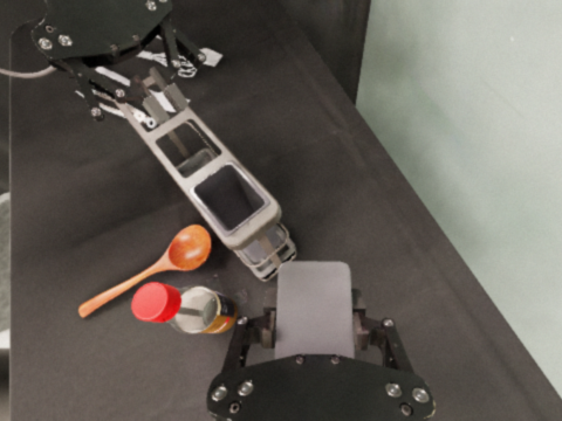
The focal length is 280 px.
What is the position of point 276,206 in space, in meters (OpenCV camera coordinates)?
(-0.002, -0.004, 0.248)

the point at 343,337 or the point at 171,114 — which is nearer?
the point at 343,337

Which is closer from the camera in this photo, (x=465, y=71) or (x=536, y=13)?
(x=536, y=13)

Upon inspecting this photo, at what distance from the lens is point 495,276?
729 mm

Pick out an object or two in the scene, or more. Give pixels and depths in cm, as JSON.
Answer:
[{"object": "wooden spoon", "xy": [185, 249], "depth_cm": 41.3}, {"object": "utensil holder", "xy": [271, 214], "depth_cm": 24.6}, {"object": "bottle", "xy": [173, 303], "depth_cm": 22.6}]

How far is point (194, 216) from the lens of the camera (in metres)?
0.436

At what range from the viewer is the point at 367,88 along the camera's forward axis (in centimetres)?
96.4

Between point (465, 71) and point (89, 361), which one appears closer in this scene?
point (89, 361)

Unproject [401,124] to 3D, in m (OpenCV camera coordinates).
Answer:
(0.390, -0.278, 0.859)

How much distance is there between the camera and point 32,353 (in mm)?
386

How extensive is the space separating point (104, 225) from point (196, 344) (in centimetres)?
23.7

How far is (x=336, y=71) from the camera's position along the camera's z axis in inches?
39.88

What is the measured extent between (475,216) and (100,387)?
2.794 ft

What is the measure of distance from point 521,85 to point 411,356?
0.504m

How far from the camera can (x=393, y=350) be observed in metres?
0.129

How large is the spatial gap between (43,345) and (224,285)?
242mm

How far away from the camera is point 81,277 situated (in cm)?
42.0

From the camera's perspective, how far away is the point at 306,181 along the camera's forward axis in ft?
1.431
